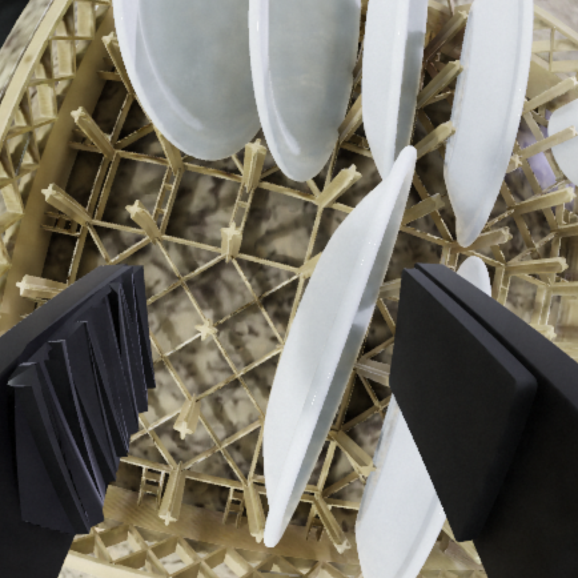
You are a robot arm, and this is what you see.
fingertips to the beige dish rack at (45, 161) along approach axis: 0.204 m
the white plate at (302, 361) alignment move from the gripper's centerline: right by 0.009 m; down by 0.026 m
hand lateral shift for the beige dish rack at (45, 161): left by 0.164 m
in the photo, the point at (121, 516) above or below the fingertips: below
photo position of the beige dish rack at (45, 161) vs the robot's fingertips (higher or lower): higher
